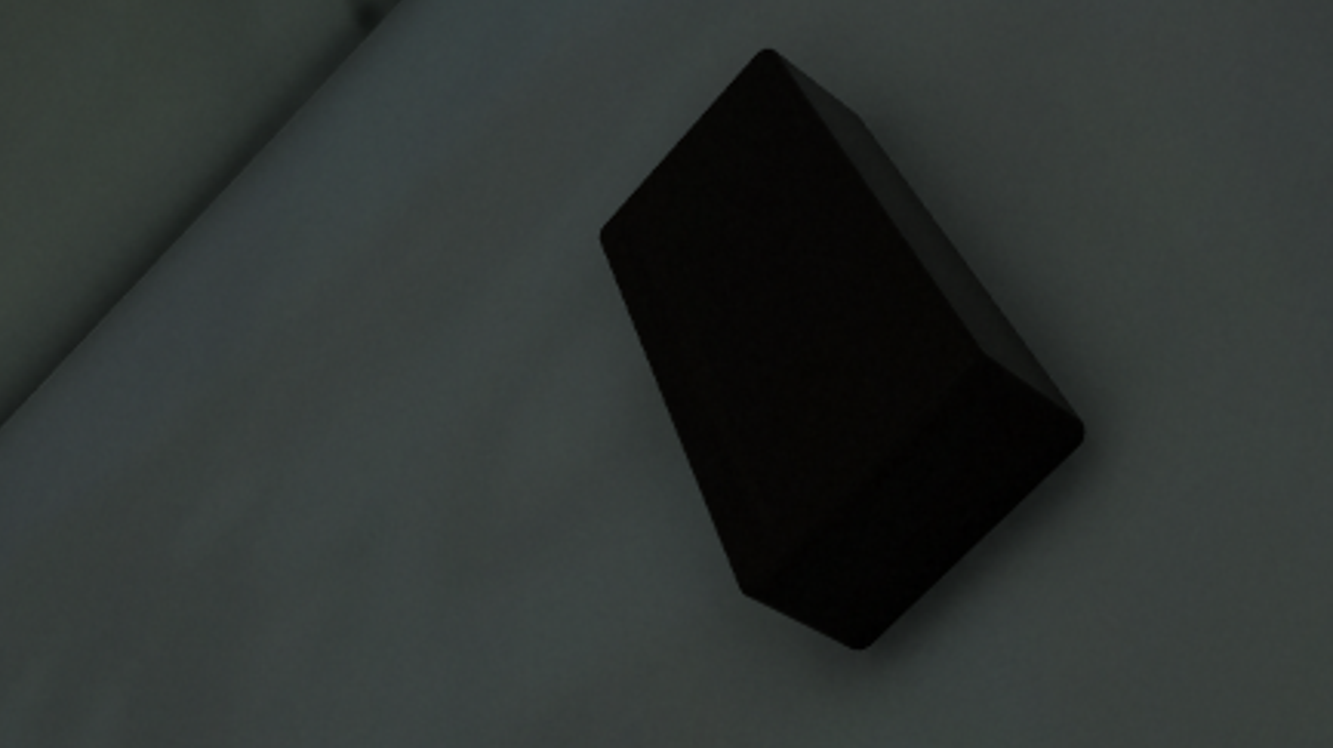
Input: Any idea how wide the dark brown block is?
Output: about 1.2 inches
